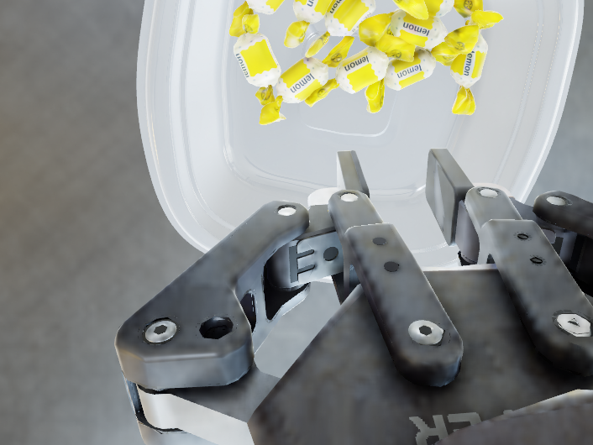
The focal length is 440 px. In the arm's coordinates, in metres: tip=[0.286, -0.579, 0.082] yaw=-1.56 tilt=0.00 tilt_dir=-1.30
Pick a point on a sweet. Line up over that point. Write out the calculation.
Sweet: pixel (401, 78)
Going straight down, the gripper lands at: (365, 116)
Gap right in the image ≈ 0.015 m
Gap up in the image ≈ 0.024 m
Image right, in the arm's axes = (cos(yaw), sin(yaw)) = (cos(-1.56), sin(-1.56)) = (0.011, -1.000)
Image up, in the arm's axes = (-sin(yaw), cos(yaw)) = (1.000, 0.011)
Move = gap right × image right + gap up × image up = 0.015 × (0.011, -1.000) + 0.024 × (1.000, 0.011) = (0.024, -0.015) m
New position = tip + move = (0.286, -0.579) + (0.024, -0.015) = (0.310, -0.594) m
Length of the move = √(0.024² + (-0.015)²) = 0.028 m
Lined up to begin with (within 0.02 m)? 0.028 ≥ 0.02, so no
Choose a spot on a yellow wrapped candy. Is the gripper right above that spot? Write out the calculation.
Yellow wrapped candy: pixel (469, 67)
Going straight down, the gripper lands at: (365, 116)
Gap right in the image ≈ 0.048 m
Gap up in the image ≈ 0.028 m
Image right, in the arm's axes = (cos(yaw), sin(yaw)) = (cos(-1.56), sin(-1.56)) = (0.011, -1.000)
Image up, in the arm's axes = (-sin(yaw), cos(yaw)) = (1.000, 0.011)
Move = gap right × image right + gap up × image up = 0.048 × (0.011, -1.000) + 0.028 × (1.000, 0.011) = (0.029, -0.048) m
New position = tip + move = (0.286, -0.579) + (0.029, -0.048) = (0.315, -0.627) m
Length of the move = √(0.029² + (-0.048)²) = 0.056 m
Lined up (within 0.02 m)? 0.056 ≥ 0.02, so no
